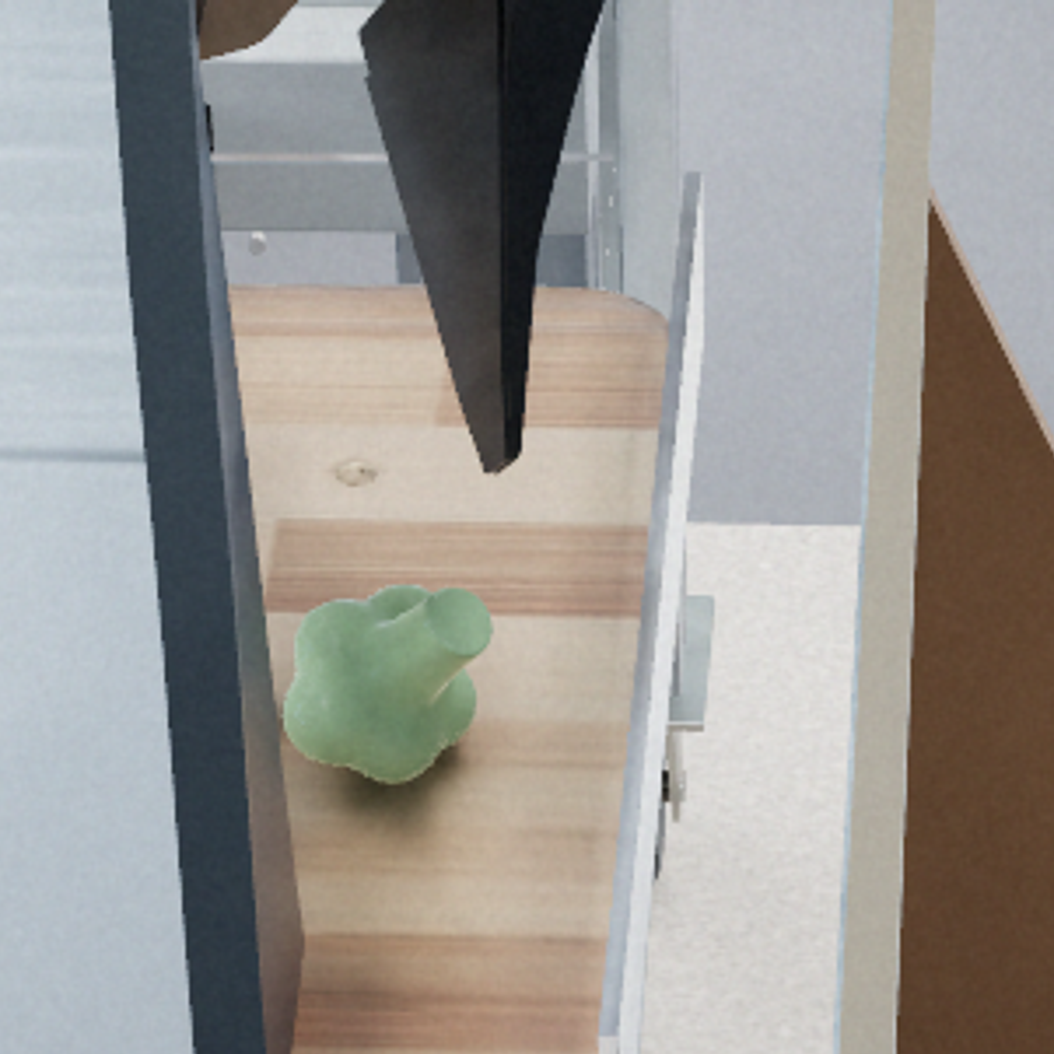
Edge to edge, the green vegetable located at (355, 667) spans 30 mm.
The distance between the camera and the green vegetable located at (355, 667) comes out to 1053 mm.
